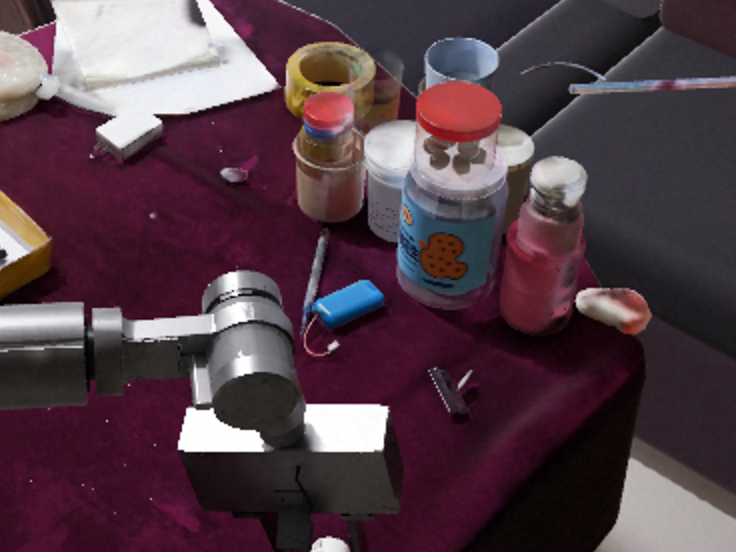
Seen from the camera, of the white papers at pixel (241, 79) and the pink bottle at pixel (551, 239) the further one is the white papers.
Side to side, the width of the pink bottle at pixel (551, 239) is about 0.07 meters.
